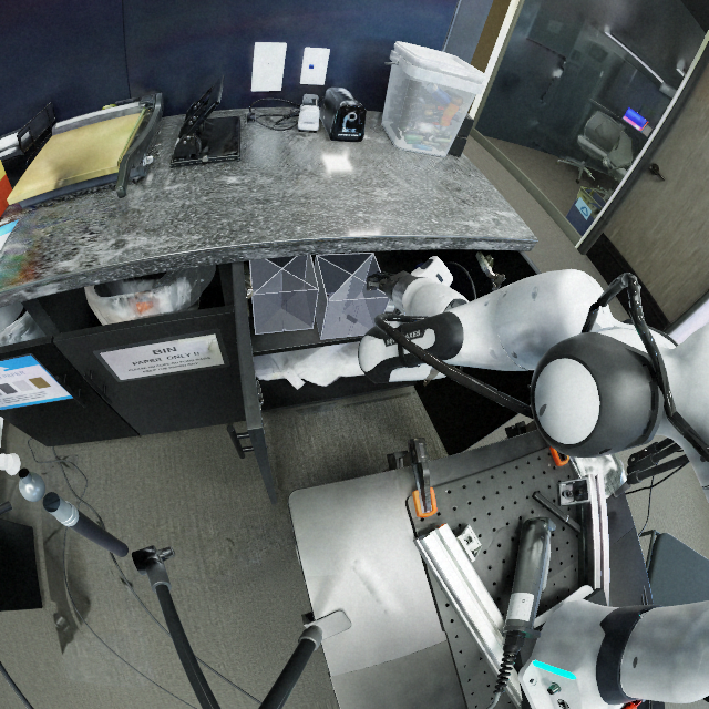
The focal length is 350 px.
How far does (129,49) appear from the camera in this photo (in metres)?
0.519

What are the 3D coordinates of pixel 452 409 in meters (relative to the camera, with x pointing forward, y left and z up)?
(1.110, -0.320, -0.179)

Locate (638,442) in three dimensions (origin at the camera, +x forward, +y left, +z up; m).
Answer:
(0.198, -0.213, -0.066)

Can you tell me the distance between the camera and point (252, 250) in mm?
519

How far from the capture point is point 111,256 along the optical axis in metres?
0.449

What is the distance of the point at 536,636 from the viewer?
0.293 meters

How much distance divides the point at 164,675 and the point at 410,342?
4.266ft

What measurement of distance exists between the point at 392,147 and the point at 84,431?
123.0cm

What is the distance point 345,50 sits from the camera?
71.7 centimetres

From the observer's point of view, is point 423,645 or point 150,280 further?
point 150,280

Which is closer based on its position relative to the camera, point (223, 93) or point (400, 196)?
point (400, 196)

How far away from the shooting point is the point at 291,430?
1.248m

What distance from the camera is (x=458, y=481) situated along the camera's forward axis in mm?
467

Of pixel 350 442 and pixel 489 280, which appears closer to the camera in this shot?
pixel 489 280

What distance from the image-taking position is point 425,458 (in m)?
0.442

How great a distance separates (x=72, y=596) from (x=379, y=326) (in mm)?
1378

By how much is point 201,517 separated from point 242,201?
3.249 feet
